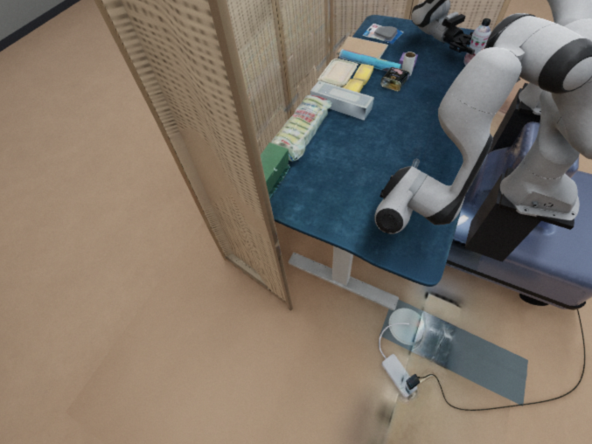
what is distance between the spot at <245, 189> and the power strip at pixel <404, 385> I'd say 1.14 m.
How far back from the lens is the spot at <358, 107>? The camera is 1.41 m from the spot at <358, 107>.
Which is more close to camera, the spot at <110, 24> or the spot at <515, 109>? The spot at <110, 24>, it seems.
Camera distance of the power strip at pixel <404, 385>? Roughly 1.61 m from the viewpoint.
